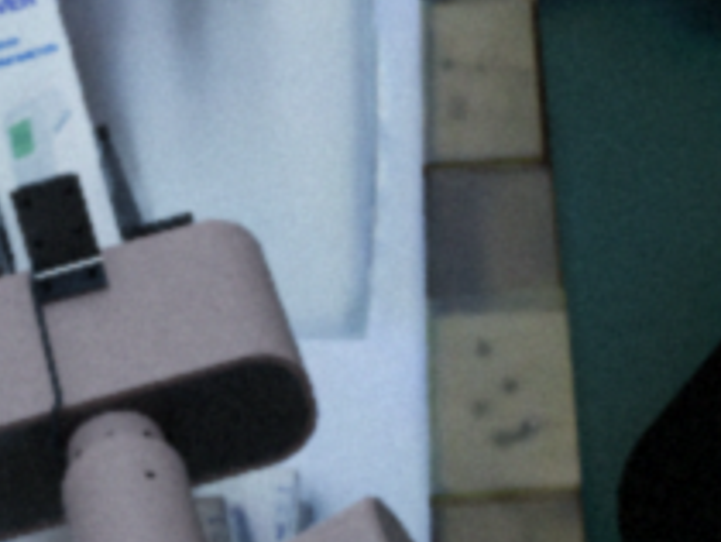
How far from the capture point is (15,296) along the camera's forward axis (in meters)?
1.437

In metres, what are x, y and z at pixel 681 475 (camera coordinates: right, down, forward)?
(0.200, 0.127, 2.361)

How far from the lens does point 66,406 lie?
137.5 centimetres

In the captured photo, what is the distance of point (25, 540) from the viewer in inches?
61.50

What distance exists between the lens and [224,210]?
1.678m

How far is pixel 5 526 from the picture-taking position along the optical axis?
4.595ft

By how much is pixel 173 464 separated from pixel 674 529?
1.032 metres

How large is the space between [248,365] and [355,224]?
295mm

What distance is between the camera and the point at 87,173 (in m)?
1.523

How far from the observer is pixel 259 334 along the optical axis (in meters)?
1.391

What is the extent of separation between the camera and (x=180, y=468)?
1.362m

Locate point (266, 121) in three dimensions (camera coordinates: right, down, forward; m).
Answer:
(-0.042, -0.067, 1.684)

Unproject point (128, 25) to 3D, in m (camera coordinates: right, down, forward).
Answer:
(-0.105, -0.111, 1.703)

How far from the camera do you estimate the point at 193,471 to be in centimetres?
140.4
